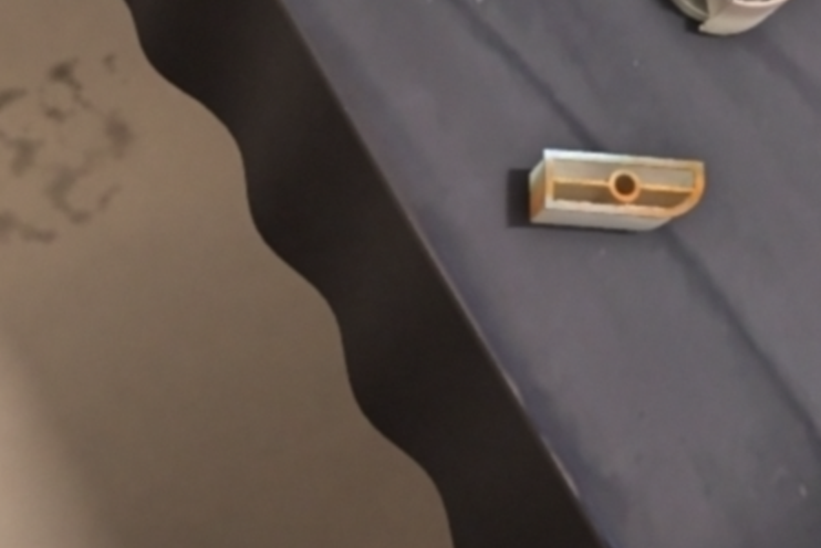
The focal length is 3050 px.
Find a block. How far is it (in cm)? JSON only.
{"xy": [635, 181], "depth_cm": 104.2}
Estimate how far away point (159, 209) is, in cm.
144.3
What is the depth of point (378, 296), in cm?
118.9
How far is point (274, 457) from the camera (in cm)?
141.3
